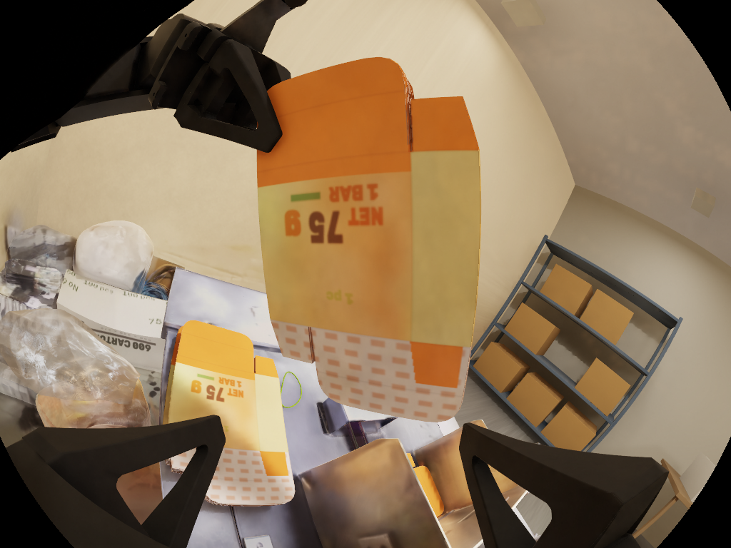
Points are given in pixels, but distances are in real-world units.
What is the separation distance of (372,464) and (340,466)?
4.6cm

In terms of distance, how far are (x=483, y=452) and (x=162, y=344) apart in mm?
1241

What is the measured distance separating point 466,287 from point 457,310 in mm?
12

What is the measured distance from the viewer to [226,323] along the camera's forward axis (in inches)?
13.51

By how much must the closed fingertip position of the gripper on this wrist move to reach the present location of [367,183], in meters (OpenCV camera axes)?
(0.012, -0.108, 0.031)

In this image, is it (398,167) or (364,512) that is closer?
(398,167)

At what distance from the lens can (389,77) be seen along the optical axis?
10.8 centimetres

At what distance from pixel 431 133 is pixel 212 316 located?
1.148ft

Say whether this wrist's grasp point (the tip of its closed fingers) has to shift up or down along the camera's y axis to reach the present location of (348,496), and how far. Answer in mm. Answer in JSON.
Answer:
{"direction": "down", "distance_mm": 138}

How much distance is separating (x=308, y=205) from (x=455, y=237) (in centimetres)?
7.6

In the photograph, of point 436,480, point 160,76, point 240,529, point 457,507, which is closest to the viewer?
point 160,76

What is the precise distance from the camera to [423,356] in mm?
135

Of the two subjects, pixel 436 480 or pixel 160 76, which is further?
pixel 436 480

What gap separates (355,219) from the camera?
132mm

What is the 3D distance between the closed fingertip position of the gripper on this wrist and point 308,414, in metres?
0.281

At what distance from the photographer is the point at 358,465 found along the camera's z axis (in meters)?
0.200

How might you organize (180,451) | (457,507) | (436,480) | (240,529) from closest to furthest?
(180,451) < (240,529) < (457,507) < (436,480)

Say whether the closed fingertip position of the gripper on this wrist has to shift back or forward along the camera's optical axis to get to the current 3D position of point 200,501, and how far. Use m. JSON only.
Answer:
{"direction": "back", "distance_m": 0.030}

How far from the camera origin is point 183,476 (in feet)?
0.219

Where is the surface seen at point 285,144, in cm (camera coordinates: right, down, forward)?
(-4.4, -7.1, 13.6)

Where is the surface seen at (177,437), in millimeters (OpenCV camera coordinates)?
(-61, 53, 64)

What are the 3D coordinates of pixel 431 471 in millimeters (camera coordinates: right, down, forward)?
(103, 308, 345)

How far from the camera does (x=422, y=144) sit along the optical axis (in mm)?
112

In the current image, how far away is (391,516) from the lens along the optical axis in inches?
6.18

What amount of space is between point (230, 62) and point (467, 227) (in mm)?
162

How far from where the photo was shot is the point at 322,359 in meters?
0.160

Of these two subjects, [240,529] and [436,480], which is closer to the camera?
[240,529]
